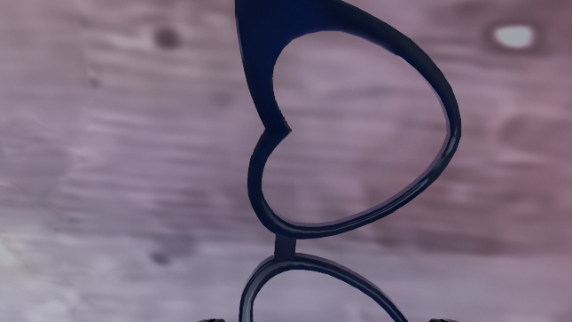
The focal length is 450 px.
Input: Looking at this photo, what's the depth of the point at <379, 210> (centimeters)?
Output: Roughly 12.8 cm.
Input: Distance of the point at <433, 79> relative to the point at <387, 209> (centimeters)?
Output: Estimated: 3.9 cm.
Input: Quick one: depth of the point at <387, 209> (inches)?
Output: It's 5.0 in away.
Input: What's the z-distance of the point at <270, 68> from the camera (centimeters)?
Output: 10.7 cm, roughly.
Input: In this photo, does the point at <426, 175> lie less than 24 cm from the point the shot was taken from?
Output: Yes
